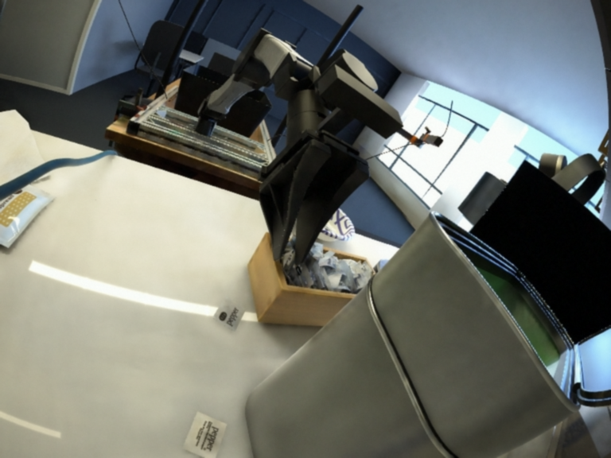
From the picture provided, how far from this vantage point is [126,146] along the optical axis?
613 millimetres

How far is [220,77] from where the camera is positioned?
3.783 ft

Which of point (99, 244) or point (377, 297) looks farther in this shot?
point (99, 244)

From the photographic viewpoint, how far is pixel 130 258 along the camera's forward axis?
9.65 inches

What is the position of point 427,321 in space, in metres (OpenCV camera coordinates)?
(0.047, 0.036, 0.091)

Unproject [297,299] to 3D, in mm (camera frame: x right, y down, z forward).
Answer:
(-9, 73, 271)

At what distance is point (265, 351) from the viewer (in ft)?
0.838

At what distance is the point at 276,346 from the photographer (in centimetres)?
26.8

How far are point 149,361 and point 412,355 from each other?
20.5cm

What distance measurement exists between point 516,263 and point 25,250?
1.772ft

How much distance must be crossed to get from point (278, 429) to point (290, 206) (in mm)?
189

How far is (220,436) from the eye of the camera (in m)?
0.160

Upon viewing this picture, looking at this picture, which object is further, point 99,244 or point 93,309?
point 99,244

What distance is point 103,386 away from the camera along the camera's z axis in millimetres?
137

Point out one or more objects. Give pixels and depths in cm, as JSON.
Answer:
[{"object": "loose pepper packet", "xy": [233, 310], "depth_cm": 27.4}, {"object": "power cable", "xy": [48, 165], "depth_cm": 12.5}]

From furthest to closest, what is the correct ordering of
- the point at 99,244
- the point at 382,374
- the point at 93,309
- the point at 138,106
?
the point at 138,106, the point at 99,244, the point at 93,309, the point at 382,374

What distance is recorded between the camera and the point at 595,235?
16.3 centimetres

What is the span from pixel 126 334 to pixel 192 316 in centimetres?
7.2
